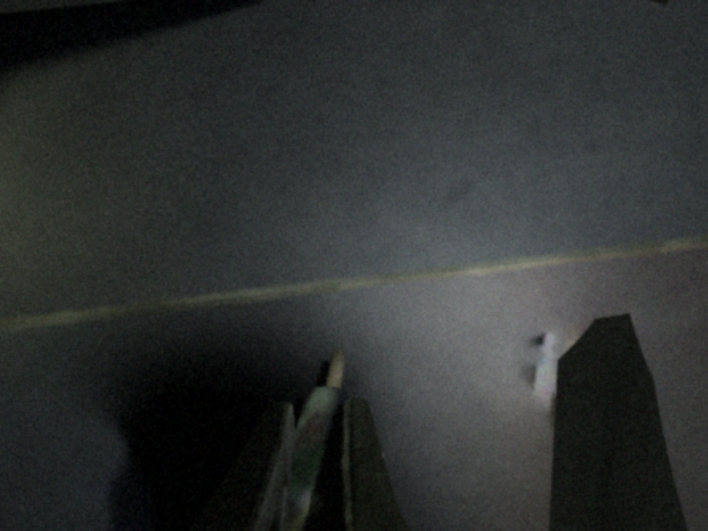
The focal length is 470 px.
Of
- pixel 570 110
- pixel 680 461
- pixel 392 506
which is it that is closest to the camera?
pixel 392 506

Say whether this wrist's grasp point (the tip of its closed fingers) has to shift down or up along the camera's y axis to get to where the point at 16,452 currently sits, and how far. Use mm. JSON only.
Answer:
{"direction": "down", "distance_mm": 20}

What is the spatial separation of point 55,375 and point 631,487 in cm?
16.5

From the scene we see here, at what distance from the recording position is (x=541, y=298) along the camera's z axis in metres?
0.15

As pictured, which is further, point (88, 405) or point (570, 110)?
point (570, 110)

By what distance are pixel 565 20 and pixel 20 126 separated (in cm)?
19.7

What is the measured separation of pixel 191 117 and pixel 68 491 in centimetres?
12.3

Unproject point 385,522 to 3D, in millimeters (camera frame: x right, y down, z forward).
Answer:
(5, 39, 72)

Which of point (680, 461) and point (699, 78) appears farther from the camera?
point (699, 78)

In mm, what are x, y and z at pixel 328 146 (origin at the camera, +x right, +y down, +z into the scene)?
(-9, -41, 161)

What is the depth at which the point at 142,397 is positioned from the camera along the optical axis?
0.14 m

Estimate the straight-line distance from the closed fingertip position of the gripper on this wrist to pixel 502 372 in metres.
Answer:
0.06

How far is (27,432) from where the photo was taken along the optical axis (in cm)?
14.1

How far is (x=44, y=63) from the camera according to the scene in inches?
6.66

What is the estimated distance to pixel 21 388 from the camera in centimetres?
14.3

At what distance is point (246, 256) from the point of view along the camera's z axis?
152mm

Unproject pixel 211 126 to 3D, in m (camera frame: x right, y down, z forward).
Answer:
(-0.049, -0.048, 0.163)

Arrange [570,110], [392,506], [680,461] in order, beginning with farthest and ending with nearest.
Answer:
[570,110] → [680,461] → [392,506]

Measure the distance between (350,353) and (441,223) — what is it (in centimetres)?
5.2

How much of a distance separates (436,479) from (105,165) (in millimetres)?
146

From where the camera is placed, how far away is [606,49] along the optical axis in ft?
0.55

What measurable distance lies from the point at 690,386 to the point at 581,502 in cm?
15.8

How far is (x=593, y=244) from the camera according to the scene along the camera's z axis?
0.15 metres

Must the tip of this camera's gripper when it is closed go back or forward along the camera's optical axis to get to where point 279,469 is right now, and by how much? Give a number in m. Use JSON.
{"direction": "back", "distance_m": 0.021}

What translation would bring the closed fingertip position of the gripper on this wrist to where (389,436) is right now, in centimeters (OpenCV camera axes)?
(1.9, 1.5, 2.9)

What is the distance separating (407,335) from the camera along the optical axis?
0.15 metres
